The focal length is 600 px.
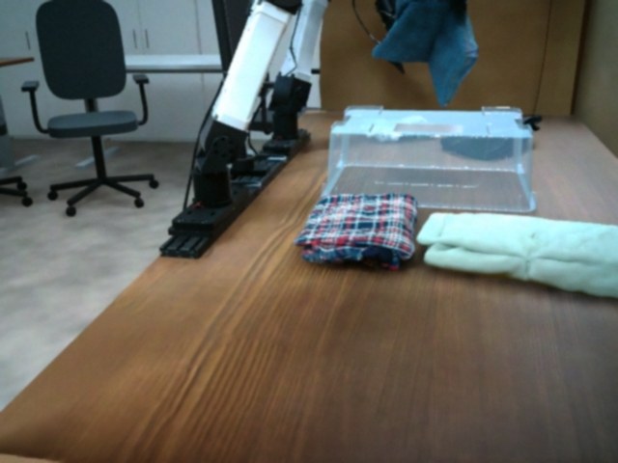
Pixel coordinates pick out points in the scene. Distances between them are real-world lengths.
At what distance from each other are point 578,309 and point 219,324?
1.430ft

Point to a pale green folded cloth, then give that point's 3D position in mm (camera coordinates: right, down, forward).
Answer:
(514, 248), at (277, 23, 805)

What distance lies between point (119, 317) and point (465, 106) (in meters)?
1.458

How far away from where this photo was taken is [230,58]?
3.797 ft

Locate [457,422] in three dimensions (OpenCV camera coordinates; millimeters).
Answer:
(135, 173, 541)

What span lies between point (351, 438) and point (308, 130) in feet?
4.216

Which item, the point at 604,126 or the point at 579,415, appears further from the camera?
the point at 604,126

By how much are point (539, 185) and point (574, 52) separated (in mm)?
797

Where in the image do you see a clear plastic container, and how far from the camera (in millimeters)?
(372,144), 1072 millimeters

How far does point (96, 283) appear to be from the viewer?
2503mm

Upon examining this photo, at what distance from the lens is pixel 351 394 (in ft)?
1.905

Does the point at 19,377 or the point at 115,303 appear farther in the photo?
the point at 19,377

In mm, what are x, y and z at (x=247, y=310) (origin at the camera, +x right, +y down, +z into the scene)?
(-77, 98, 743)

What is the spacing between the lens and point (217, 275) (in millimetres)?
838

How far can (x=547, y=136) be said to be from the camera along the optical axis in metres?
1.578

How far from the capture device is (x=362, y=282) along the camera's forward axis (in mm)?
807

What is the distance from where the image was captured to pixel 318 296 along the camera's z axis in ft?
2.532

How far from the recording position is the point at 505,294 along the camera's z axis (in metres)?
0.764

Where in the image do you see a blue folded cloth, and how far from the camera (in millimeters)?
(438, 31), 1180 millimeters

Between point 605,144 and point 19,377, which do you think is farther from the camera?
point 19,377
